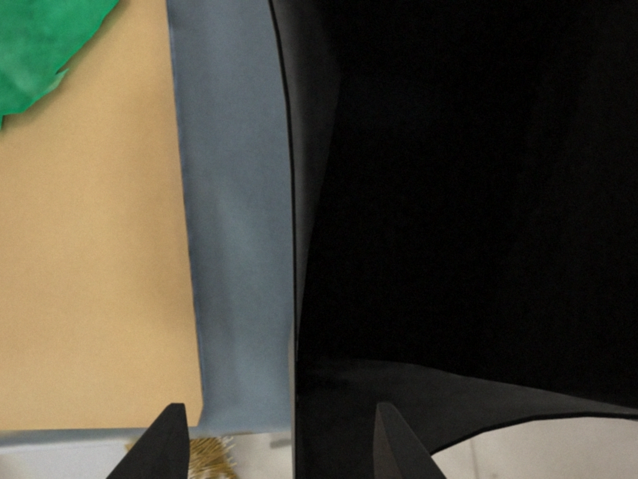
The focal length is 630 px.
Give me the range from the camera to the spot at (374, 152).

49 cm

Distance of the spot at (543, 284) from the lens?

35 cm

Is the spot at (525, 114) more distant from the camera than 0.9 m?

No

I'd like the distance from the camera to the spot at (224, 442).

123 cm

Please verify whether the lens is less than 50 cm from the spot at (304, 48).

Yes

